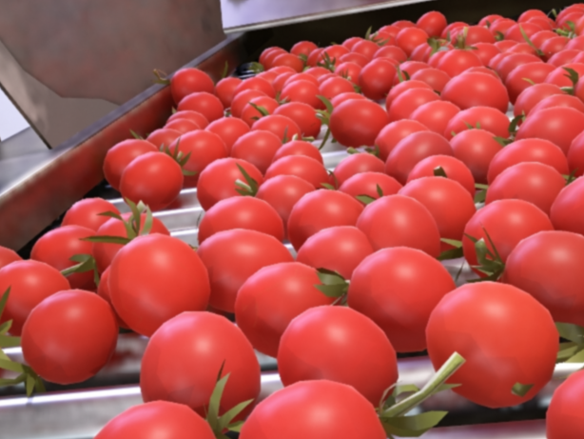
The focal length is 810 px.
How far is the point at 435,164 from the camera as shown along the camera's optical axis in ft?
0.928

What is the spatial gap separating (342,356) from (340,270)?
61 mm

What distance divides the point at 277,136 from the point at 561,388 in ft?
0.883

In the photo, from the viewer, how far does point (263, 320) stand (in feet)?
0.675

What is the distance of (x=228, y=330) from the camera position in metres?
0.184

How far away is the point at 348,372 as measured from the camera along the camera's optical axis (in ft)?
0.562

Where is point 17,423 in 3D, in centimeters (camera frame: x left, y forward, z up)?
(7.2, 21.1, -5.3)

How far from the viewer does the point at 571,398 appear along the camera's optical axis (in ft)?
0.464

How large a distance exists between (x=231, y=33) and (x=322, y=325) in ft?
2.087

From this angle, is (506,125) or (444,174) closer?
(444,174)

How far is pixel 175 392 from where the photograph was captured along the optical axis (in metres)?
0.175

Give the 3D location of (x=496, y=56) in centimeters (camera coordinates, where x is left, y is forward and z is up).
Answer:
(-12.4, 49.2, 9.8)

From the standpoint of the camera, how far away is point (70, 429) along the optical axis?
0.208 metres

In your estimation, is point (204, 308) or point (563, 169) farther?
point (563, 169)

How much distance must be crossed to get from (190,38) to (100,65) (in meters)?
0.200

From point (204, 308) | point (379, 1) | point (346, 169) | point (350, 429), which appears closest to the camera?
point (350, 429)

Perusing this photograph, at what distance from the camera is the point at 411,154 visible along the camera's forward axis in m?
0.304

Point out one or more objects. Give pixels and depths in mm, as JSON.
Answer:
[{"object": "loose red cherry tomatoes", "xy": [377, 298], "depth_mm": 198}]
